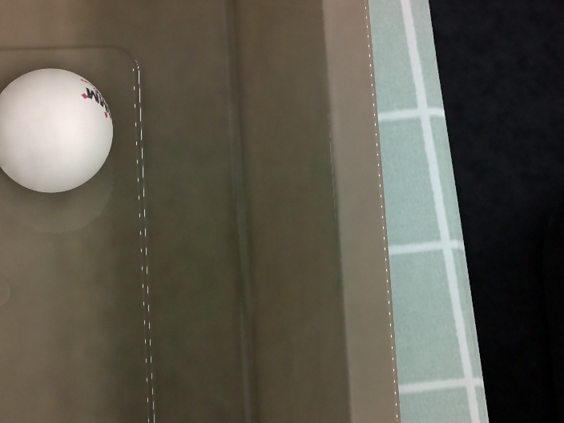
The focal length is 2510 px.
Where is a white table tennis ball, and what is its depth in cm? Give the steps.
Location: (34, 130)
Opposite edges: (50, 68), (50, 192)
Apparent size = 192 − 68 = 124 px
Physical size ≈ 4.0 cm
Distance = focal length × physical size / apparent size = 2510 × 4.0 / 124 = 81.0 cm
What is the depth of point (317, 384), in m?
0.749
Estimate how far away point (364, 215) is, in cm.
73.8
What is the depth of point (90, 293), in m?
0.819
